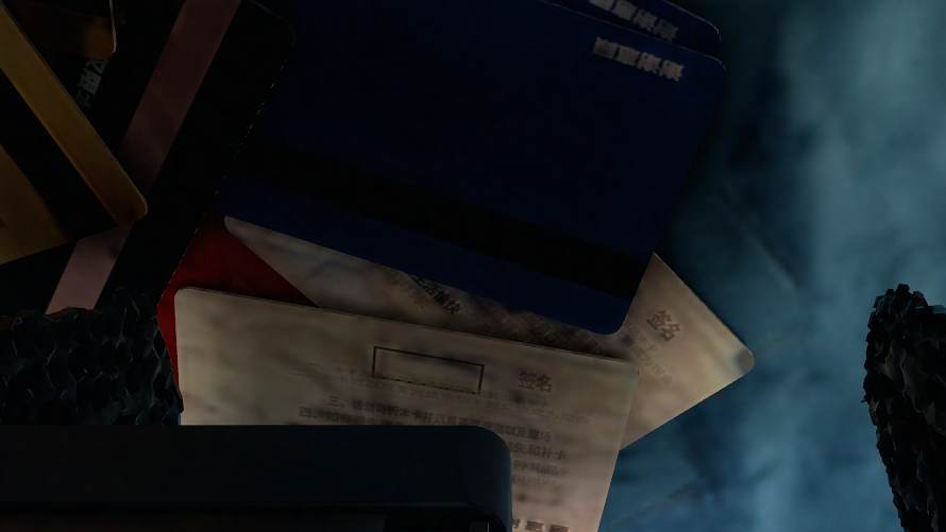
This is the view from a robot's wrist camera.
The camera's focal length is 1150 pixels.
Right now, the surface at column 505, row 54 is 0.049 m from the gripper tips.
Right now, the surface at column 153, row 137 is 0.078 m from the gripper tips.
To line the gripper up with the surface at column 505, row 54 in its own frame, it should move 0.003 m to the left and 0.031 m up.
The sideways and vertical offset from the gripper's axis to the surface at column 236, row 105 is 0.046 m to the left and 0.022 m up.
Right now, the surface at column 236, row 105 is 0.067 m from the gripper tips.
